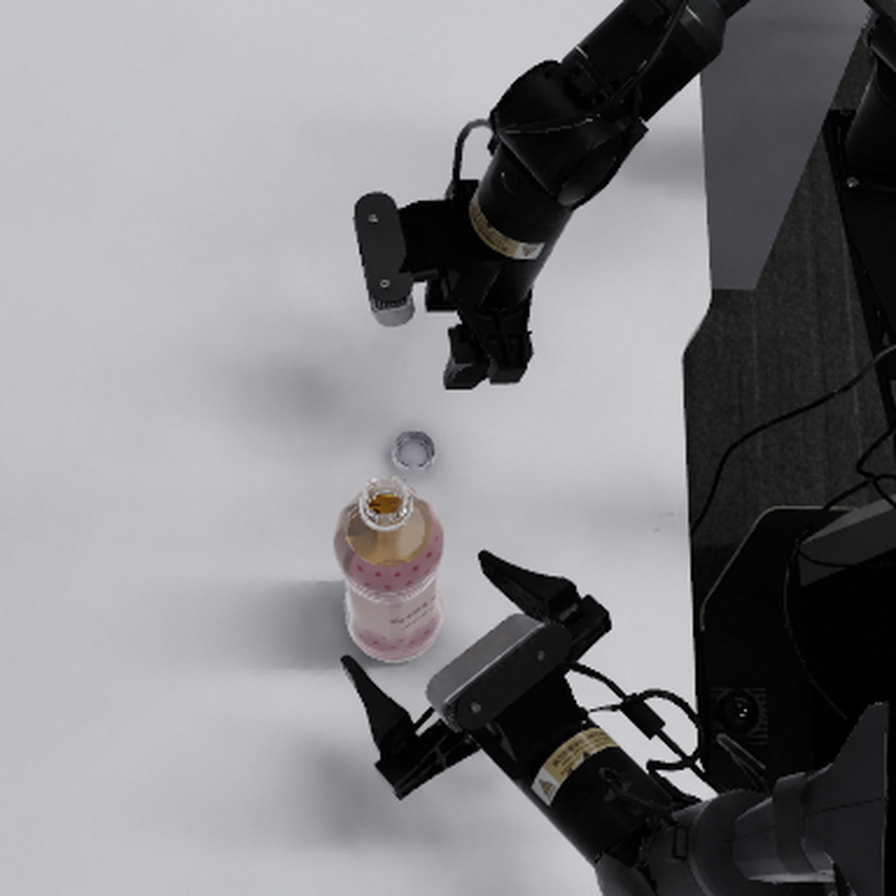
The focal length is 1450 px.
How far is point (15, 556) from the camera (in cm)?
99.6
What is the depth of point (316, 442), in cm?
105.4
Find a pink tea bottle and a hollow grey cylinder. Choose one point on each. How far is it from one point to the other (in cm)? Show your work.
Pink tea bottle: pixel (404, 614), depth ≈ 90.3 cm
Hollow grey cylinder: pixel (418, 444), depth ≈ 105.8 cm
Gap across the image ≈ 10.7 cm
Depth gap = 105.8 - 90.3 = 15.5 cm
Distance = sqrt(gap across the image^2 + depth gap^2) = sqrt(10.7^2 + 15.5^2) = 18.8 cm
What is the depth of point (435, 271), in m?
0.860
